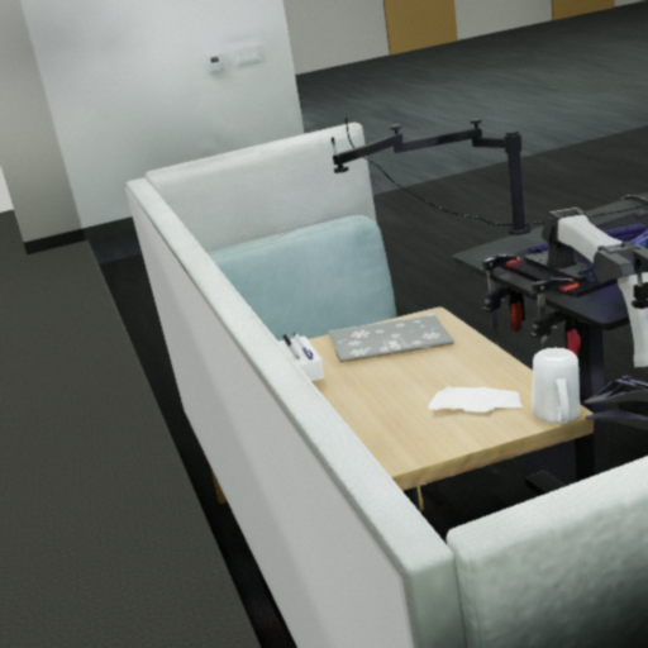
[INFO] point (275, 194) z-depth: 2.7 metres.
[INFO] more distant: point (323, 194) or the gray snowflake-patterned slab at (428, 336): Point (323, 194).
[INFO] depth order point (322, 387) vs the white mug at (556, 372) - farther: Point (322, 387).
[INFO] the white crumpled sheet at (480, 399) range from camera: 1.8 metres.
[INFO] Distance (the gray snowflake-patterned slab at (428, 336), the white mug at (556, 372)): 0.5 metres.
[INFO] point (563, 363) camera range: 1.7 metres.
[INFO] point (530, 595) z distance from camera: 0.9 metres.
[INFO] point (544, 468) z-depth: 2.9 metres.
